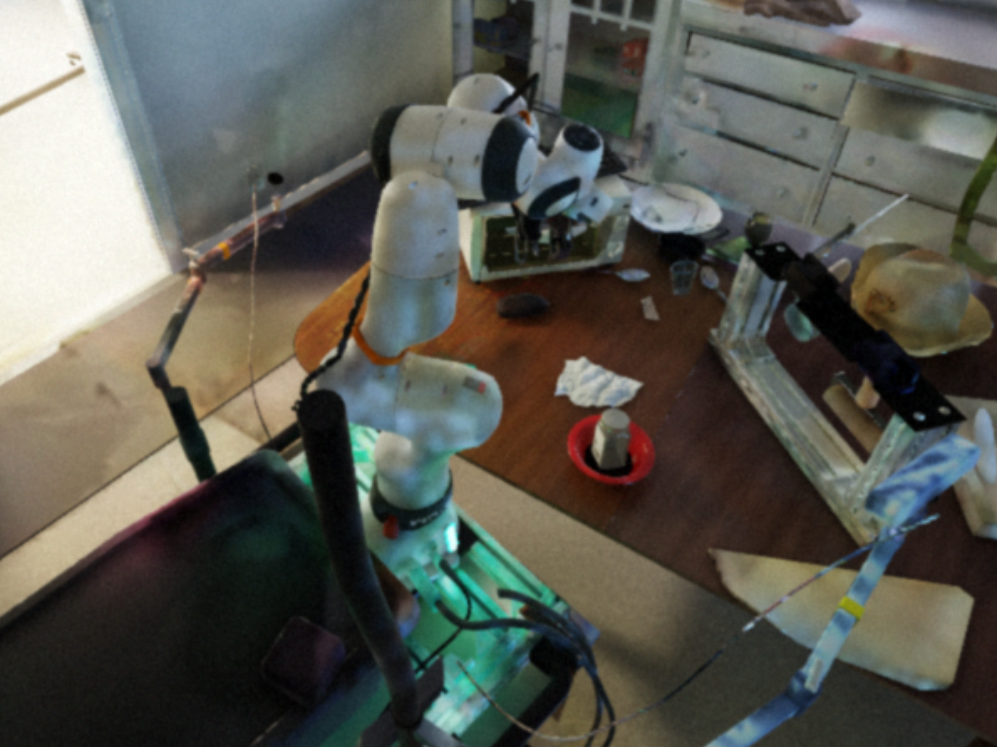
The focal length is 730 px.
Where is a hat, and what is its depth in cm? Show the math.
Pixel: (919, 277)
Edge pixels: (863, 255), (979, 343)
Span in pixels = sqrt((979 - 863)^2 + (343 - 255)^2) = 146 px
Physical span: about 28.8 cm
Distance = focal length * physical span / span in pixels = 730 * 28.8 / 146 = 144.0 cm
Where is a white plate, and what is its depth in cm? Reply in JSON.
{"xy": [664, 215], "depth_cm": 184.4}
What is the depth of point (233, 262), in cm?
302.5
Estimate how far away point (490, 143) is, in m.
0.855
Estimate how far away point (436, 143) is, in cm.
88.1
